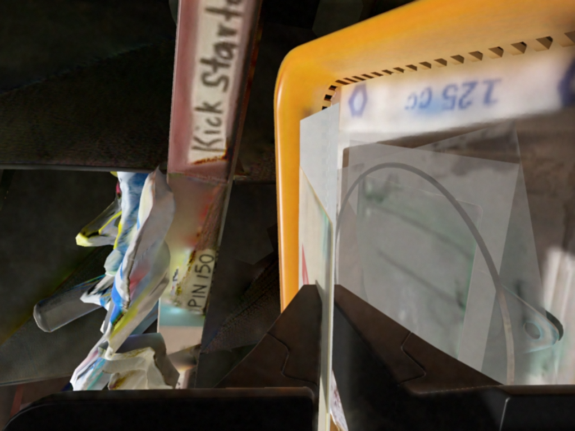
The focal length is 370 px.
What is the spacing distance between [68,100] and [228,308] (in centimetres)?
27.8

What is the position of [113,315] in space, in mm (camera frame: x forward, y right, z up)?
(230, -107, -61)

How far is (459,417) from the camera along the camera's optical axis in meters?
0.041

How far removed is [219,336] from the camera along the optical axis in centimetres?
41.6

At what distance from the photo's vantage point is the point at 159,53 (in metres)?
0.376

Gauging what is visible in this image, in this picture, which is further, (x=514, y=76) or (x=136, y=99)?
(x=136, y=99)

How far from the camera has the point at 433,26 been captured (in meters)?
0.125

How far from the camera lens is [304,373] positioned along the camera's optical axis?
58 mm

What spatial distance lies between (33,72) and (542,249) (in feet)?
1.126

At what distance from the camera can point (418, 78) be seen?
17.0 cm

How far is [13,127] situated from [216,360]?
1.679ft

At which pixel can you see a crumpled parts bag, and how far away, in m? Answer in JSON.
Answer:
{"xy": [132, 287], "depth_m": 0.210}

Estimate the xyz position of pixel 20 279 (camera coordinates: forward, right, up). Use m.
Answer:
(0.410, -0.293, -0.070)

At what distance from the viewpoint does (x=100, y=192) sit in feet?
1.783

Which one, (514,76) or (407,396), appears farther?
(514,76)

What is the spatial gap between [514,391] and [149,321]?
12.92 inches

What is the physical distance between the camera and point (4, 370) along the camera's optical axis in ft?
1.114

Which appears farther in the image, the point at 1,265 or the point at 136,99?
the point at 1,265
